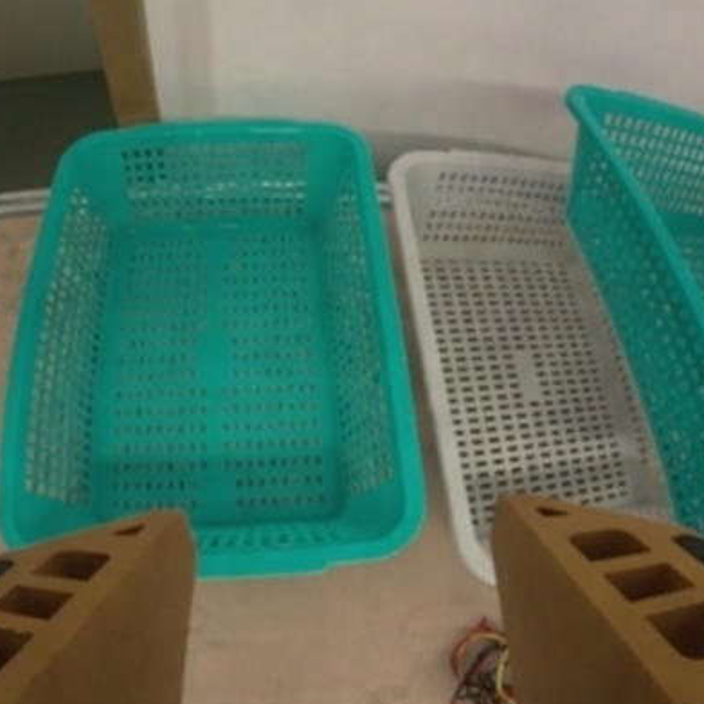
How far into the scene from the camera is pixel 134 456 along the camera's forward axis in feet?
1.21

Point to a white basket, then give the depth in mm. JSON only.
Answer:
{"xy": [416, 175], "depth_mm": 418}

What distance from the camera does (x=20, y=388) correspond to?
0.28 meters

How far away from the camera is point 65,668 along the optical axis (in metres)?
0.04

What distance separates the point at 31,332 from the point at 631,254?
1.290 feet

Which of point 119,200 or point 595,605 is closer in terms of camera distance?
point 595,605

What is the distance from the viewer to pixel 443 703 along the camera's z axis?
324 mm

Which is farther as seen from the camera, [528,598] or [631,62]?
[631,62]

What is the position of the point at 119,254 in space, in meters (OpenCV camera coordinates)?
(-0.221, -0.094, 0.443)

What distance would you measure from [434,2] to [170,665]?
1.677 feet

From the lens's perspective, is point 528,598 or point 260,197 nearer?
point 528,598

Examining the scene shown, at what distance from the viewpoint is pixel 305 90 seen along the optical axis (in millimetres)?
489

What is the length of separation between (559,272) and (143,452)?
1.474 ft

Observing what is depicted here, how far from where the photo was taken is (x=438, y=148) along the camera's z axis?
22.61 inches

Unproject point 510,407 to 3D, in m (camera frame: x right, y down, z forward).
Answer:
(0.140, 0.049, 0.432)

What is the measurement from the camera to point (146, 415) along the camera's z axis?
15.20 inches

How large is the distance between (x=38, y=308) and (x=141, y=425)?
12.7 cm

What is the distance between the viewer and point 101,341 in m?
0.40
